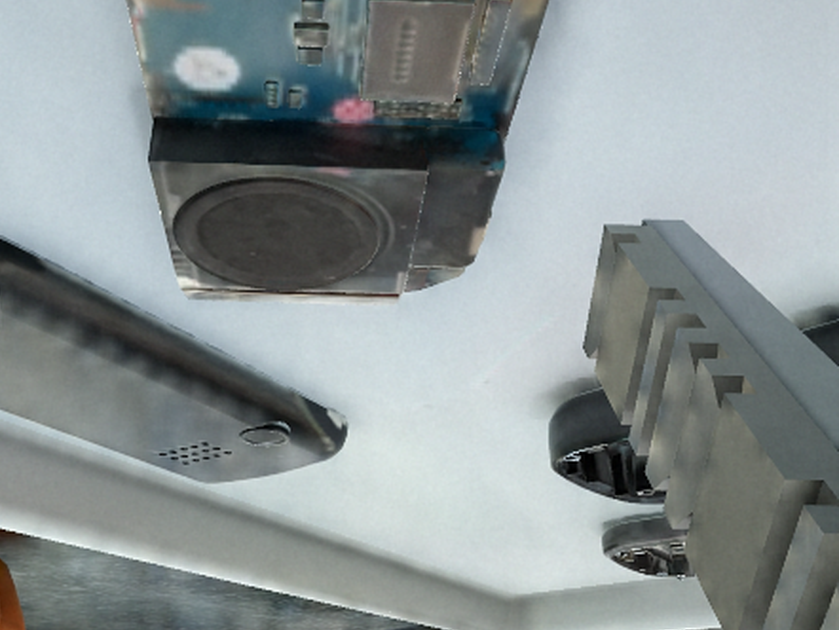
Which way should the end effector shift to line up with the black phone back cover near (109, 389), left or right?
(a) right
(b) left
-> b
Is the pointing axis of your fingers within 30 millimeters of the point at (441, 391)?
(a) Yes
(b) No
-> b
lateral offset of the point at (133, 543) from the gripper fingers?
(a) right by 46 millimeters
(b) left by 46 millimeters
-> b
